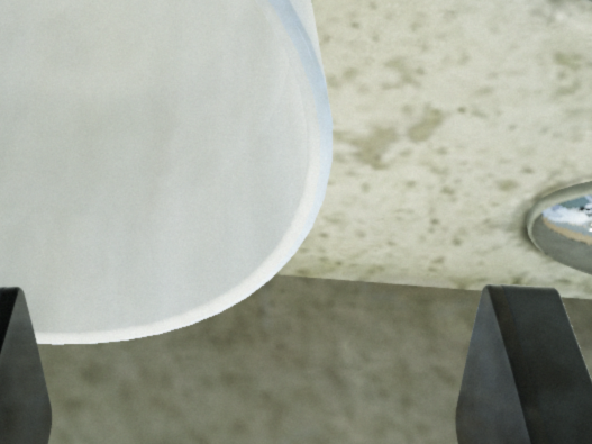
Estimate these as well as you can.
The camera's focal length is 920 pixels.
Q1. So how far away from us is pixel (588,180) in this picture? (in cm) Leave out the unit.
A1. 26.8

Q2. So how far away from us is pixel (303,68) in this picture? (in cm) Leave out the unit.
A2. 9.5

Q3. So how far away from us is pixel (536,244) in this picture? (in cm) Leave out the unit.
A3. 28.2

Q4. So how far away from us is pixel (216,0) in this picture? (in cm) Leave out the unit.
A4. 17.2

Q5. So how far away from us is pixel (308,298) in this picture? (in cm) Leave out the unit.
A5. 30.7

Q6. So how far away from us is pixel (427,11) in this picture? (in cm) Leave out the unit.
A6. 22.5

